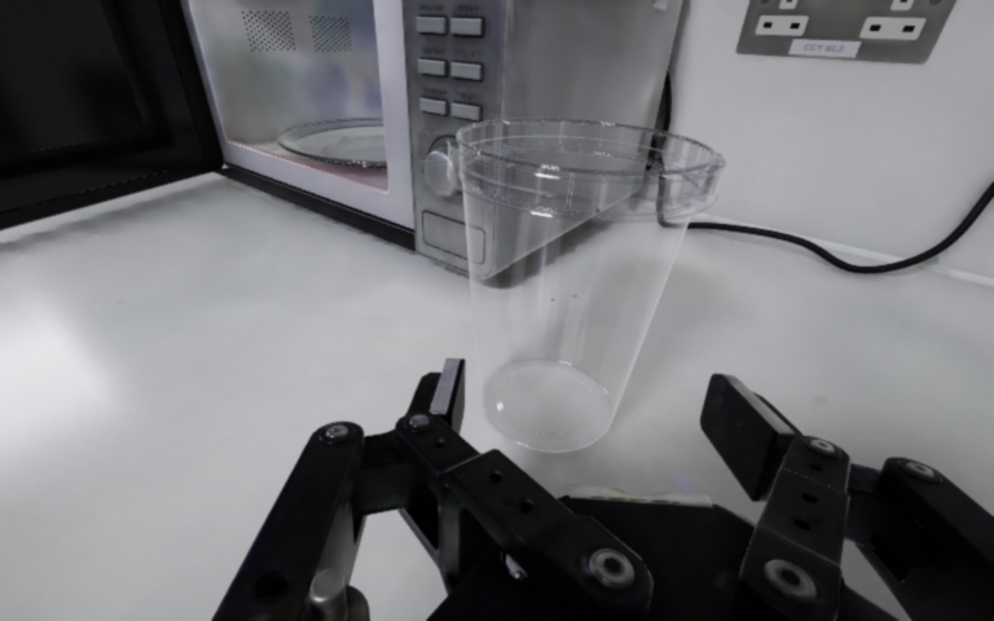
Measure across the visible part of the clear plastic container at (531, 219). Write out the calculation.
Actual size: about 15.7 cm
Edges: (555, 452), (570, 119)
Size in pixels = sqrt((570 - 555)^2 + (452 - 119)^2) = 333 px
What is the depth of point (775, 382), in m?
0.261
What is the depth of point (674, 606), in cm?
6.9
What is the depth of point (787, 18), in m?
0.396
